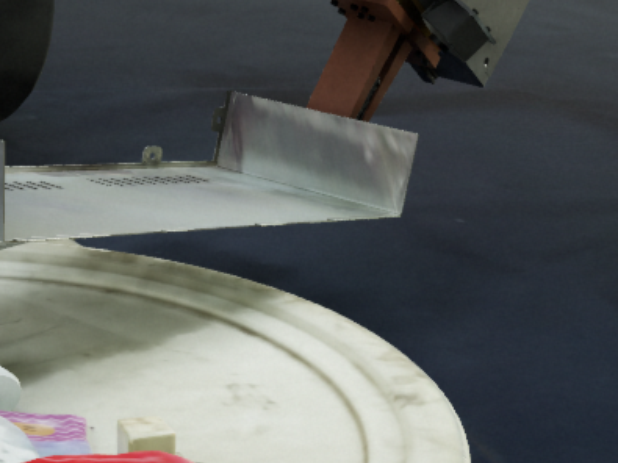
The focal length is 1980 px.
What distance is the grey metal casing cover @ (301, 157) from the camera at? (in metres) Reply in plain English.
Judging by eye, the grey metal casing cover @ (301, 157) is 0.958m from the camera.
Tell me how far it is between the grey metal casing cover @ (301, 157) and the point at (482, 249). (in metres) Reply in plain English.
The segment joining the grey metal casing cover @ (301, 157) and the point at (482, 249) has a length of 0.152m.
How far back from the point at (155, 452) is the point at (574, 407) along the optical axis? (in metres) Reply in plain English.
The depth of the point at (574, 407) exceeds that of the point at (155, 452) by 0.339m.
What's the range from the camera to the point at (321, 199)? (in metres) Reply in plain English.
From the viewpoint of this photo, the point at (321, 199) is 0.934m away.
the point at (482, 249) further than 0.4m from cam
Yes
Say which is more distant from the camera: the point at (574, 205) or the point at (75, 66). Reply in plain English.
Between the point at (75, 66) and the point at (574, 205), the one that lies farther from the camera is the point at (75, 66).
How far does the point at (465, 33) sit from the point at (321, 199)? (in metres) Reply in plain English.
Between the point at (321, 199) and the point at (465, 33), the distance is 0.105m.
